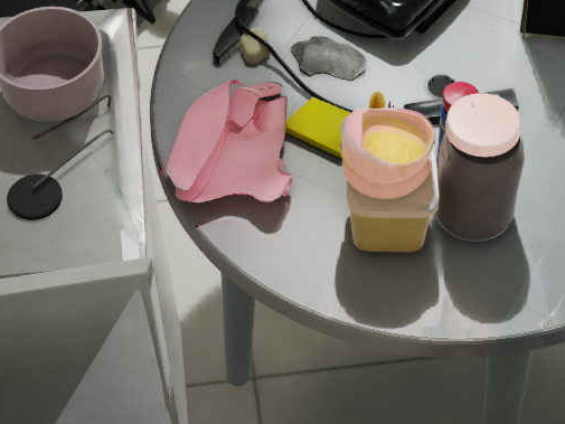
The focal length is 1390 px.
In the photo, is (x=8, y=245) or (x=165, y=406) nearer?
(x=8, y=245)

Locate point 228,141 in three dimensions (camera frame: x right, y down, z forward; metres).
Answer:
(-0.082, -0.108, 2.124)

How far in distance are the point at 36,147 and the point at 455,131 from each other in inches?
23.12

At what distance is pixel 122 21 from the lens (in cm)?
210.3

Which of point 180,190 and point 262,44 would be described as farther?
point 262,44

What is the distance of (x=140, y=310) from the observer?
1.876 m

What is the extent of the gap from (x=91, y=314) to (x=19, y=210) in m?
0.172

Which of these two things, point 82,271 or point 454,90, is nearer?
point 82,271

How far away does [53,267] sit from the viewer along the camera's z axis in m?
1.832

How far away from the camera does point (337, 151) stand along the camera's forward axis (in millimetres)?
2107

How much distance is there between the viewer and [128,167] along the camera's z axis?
1933 mm

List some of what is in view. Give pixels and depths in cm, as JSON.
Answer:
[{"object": "pink bowl", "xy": [403, 144], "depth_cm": 194.0}, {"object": "pink bib", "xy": [206, 141], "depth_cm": 208.1}, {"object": "dark jar", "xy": [465, 191], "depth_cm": 192.5}]

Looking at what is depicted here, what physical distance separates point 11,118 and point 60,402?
1.392 ft

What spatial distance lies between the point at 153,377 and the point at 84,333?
15.6 cm

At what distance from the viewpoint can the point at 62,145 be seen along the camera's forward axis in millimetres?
1957

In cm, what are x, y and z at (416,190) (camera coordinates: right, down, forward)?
(18.7, -3.0, 193.9)

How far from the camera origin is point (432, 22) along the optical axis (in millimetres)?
2284

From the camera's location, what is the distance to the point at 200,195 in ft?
6.761
